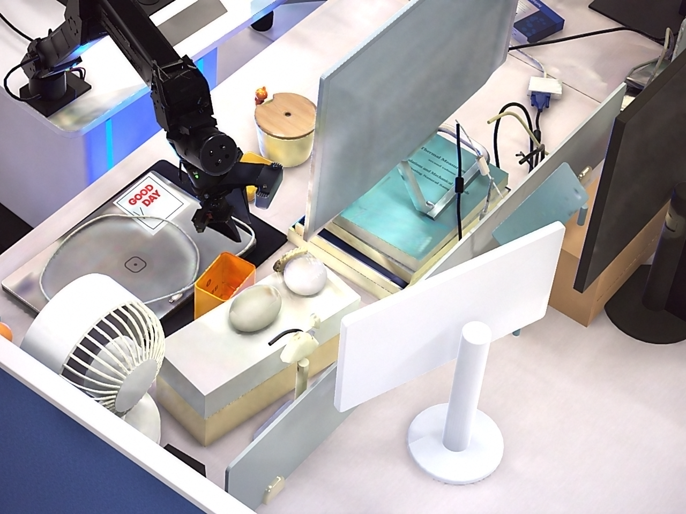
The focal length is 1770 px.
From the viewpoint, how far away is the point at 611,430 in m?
2.591

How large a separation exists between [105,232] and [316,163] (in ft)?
1.534

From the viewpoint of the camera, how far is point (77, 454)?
2240mm

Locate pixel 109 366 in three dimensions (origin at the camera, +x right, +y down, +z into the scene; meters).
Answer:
(-0.302, 0.141, 2.285)

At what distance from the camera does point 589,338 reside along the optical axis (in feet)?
8.879

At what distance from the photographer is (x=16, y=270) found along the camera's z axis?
2690 millimetres

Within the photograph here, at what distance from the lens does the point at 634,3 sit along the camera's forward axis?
10.663 feet

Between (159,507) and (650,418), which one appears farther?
(650,418)

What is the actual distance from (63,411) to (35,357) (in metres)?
0.138

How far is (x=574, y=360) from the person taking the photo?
8.776 ft

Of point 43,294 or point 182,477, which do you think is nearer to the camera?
point 182,477

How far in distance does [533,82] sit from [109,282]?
101.4cm

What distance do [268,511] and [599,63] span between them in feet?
3.692

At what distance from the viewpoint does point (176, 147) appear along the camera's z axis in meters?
2.478

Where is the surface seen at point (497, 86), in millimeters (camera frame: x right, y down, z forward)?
(268, -297, 3081)

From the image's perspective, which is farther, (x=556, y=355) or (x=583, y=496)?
(x=556, y=355)

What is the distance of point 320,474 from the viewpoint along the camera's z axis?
2.502m
